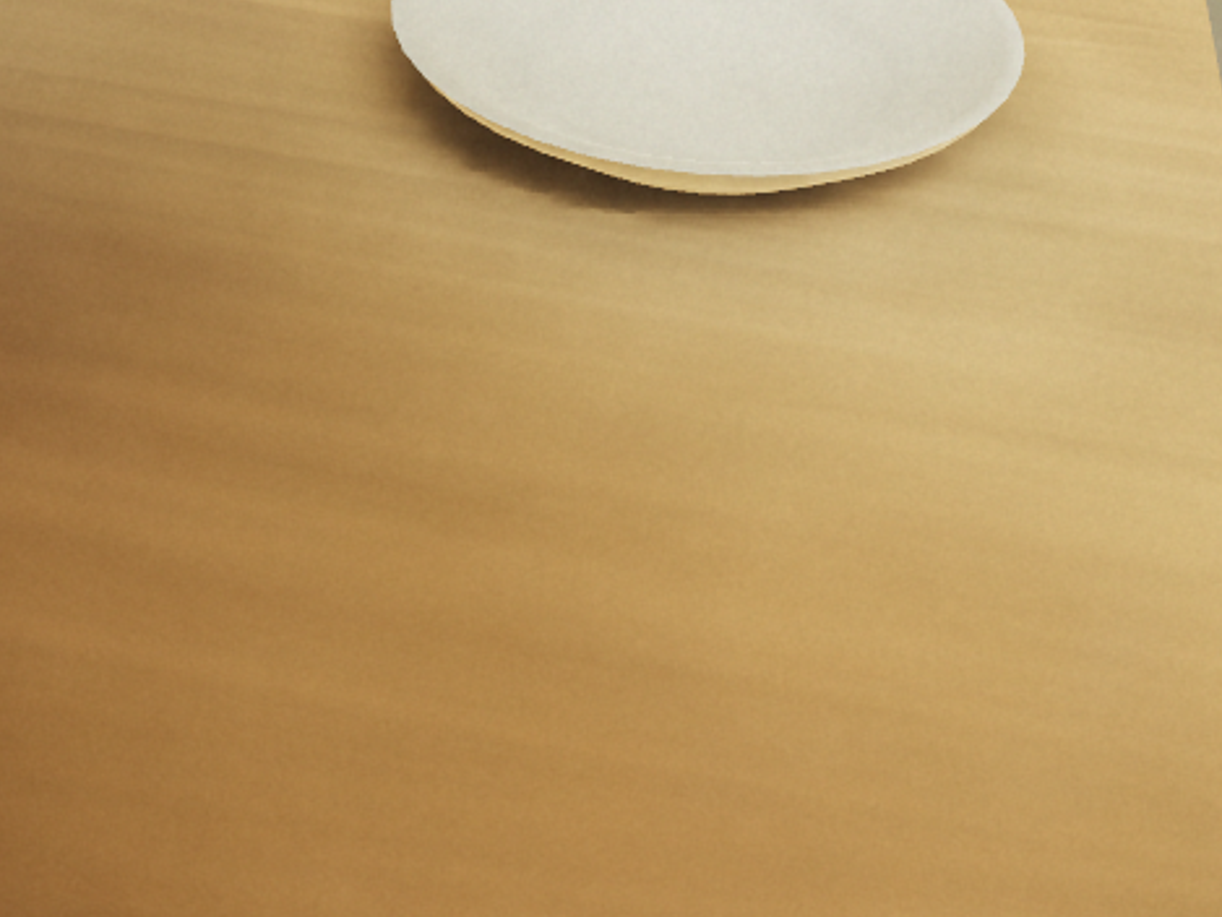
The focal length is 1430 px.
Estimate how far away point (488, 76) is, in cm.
20.3
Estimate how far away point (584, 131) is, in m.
0.202
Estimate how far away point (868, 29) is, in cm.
23.5
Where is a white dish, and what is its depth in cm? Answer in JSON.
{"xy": [694, 58], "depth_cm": 22.4}
